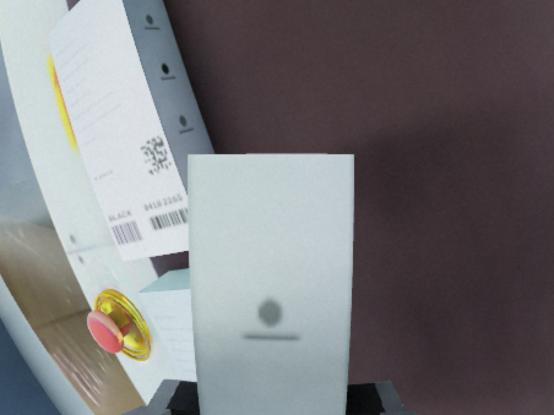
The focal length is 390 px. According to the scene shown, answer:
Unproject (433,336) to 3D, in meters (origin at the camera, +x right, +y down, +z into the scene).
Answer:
(0.086, 0.072, 0.198)

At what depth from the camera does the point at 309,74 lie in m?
0.18

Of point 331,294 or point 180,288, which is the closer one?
point 331,294

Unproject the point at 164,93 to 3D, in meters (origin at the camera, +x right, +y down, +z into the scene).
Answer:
(-0.059, -0.059, 0.195)

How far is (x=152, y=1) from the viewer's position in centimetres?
19.5

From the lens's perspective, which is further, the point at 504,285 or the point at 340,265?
the point at 504,285

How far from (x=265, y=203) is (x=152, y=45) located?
6.14 inches

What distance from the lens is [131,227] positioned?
0.743 ft

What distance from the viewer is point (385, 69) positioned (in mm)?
164

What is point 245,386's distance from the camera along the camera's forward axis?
0.08 metres

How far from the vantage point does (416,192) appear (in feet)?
0.58

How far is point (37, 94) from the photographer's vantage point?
0.30 meters

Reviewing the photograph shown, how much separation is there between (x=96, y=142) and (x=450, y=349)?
0.784 ft

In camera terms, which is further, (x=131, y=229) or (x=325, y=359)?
(x=131, y=229)

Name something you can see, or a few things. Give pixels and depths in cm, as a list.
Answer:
- light grey product box (258,261): 7.9 cm
- red stop button (99,328): 30.8 cm

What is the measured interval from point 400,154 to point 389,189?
0.71 inches

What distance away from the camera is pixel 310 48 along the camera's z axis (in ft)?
0.58
